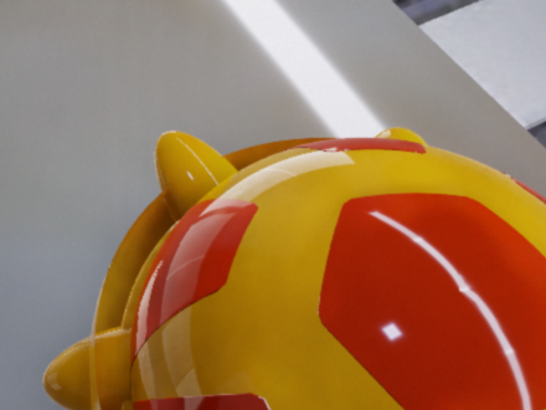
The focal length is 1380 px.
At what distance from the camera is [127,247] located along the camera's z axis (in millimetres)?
171

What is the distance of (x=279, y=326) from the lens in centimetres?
14.0

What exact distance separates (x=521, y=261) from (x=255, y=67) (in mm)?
114

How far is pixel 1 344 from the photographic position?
0.208 metres

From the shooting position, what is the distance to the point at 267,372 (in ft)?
0.455

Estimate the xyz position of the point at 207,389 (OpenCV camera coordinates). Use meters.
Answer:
(-0.007, 0.019, 0.142)

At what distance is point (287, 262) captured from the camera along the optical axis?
0.143m

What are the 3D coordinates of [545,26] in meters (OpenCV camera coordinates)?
(0.052, -0.034, 0.264)

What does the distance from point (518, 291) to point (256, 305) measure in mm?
27

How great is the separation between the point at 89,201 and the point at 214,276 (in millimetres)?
85

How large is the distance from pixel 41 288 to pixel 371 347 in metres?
0.091

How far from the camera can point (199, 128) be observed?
9.44 inches

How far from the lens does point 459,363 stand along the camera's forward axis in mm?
136

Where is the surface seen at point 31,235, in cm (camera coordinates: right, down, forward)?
(-3.9, 0.5, 22.2)

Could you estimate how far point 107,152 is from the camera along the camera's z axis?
0.771 ft

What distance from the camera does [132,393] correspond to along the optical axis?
0.155 meters
